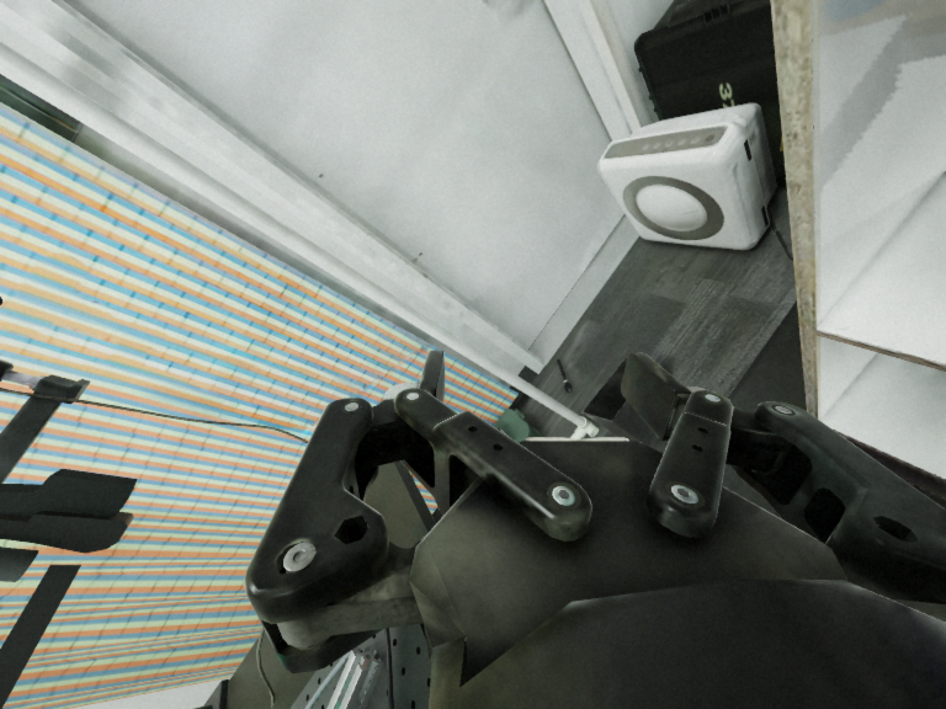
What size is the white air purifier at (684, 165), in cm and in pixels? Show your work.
Physical size ~ 43.3 cm
Opposite edges: (675, 116), (700, 245)
Size in the image = sqrt((700 - 675)**2 + (245 - 116)**2) = 131 px
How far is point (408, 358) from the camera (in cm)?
103.6
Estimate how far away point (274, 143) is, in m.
0.83
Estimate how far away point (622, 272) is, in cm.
141.5
